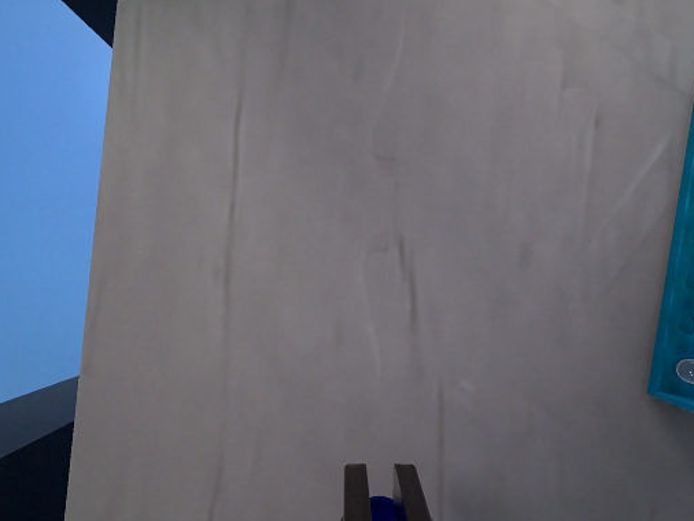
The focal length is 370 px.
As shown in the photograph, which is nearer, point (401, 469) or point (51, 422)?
point (401, 469)

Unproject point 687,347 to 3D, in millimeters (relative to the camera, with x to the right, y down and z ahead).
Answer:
(177, 45, 193)

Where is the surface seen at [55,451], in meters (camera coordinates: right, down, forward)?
(-0.295, 0.194, 0.378)

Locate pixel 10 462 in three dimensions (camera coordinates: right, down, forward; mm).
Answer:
(-295, 177, 327)

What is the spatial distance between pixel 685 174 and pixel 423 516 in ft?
0.725

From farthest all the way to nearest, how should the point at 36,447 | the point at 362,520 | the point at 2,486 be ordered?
the point at 36,447 > the point at 2,486 > the point at 362,520

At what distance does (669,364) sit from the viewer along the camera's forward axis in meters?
0.193

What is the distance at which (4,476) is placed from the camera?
0.322 meters

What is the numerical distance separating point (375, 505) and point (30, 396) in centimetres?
53.3

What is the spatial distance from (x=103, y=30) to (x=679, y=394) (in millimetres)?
738

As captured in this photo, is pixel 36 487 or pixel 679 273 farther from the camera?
pixel 36 487

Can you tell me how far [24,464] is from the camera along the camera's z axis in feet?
1.120

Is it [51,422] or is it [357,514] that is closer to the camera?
[357,514]

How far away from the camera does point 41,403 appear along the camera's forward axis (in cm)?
44.1

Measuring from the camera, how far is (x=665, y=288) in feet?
0.645

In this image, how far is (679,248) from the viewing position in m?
0.194

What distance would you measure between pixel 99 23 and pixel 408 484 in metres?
0.675

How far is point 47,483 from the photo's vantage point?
37.0 centimetres

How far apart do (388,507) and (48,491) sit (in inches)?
16.98

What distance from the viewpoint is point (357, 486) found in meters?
0.104

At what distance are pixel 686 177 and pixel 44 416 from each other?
590 millimetres

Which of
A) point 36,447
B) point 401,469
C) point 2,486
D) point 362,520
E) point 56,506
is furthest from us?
point 56,506

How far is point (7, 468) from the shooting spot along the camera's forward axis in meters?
0.325
